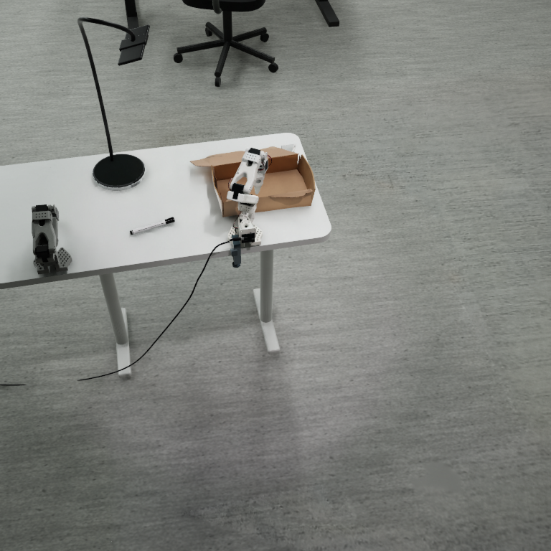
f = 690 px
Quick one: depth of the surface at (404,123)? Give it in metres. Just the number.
3.84
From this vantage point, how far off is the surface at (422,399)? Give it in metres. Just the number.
2.63
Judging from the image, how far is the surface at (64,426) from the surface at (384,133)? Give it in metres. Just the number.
2.29
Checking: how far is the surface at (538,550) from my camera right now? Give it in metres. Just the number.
2.25
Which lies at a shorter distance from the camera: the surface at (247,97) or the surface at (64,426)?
surface at (64,426)
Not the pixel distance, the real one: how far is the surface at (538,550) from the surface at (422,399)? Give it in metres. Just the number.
0.64
